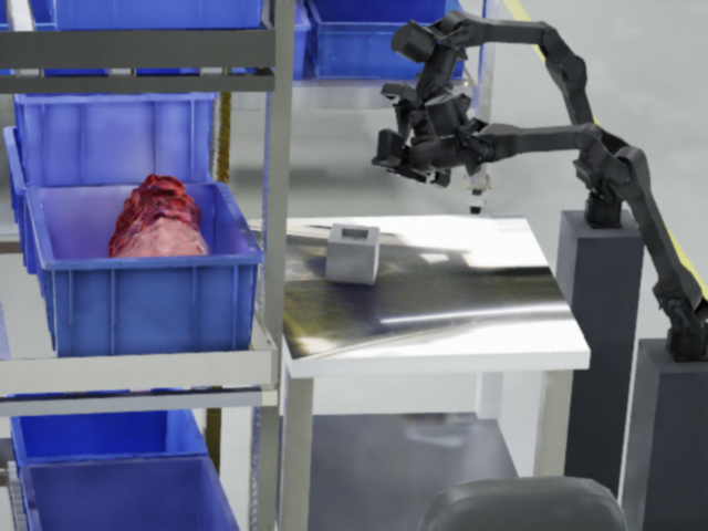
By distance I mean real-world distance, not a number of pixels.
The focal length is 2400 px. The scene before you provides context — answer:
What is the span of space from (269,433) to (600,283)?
98.8 centimetres

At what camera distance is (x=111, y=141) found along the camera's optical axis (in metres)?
4.313

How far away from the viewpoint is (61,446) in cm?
503.4

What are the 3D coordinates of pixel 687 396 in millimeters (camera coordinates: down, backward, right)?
(234, -4283, 594)

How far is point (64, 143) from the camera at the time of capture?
169.28 inches

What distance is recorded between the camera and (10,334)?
19.616ft

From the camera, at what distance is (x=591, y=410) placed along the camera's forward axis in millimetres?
4964

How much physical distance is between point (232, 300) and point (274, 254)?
12.7 cm

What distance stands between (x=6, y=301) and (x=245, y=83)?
8.469ft

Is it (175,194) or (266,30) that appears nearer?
(266,30)

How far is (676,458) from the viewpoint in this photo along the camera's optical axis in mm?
4333

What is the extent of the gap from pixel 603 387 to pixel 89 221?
1223 mm

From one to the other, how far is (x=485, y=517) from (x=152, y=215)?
1.008 metres

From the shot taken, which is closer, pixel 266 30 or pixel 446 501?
pixel 446 501

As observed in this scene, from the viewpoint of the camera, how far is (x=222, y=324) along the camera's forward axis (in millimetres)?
3933

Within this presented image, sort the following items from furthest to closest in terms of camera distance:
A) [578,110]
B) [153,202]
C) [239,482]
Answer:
[239,482] > [578,110] > [153,202]

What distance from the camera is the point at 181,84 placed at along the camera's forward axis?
3.688 m

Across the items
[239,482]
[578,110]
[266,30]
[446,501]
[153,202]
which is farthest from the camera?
[239,482]

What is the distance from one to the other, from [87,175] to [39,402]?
589 millimetres

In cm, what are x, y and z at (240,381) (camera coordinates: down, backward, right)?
(18.9, -393.3, -18.5)

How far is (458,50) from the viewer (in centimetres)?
456.4

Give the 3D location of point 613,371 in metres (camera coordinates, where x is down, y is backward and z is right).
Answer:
(0.217, -4.933, 0.532)

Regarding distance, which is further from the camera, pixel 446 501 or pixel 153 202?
pixel 153 202
